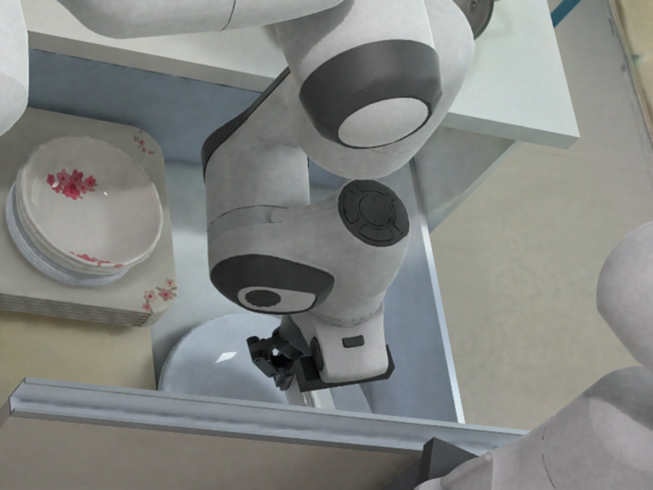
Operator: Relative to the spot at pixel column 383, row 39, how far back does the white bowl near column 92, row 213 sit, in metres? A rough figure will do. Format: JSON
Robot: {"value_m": 0.7}
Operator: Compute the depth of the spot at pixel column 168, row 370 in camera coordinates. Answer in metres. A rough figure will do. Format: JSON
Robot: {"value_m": 2.1}
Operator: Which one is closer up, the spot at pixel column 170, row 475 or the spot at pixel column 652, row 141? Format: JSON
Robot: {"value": "spot at pixel column 170, row 475"}
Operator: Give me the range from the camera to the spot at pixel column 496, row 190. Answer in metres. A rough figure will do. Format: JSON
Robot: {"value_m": 3.2}
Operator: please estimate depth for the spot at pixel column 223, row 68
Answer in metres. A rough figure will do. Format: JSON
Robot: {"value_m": 1.8}
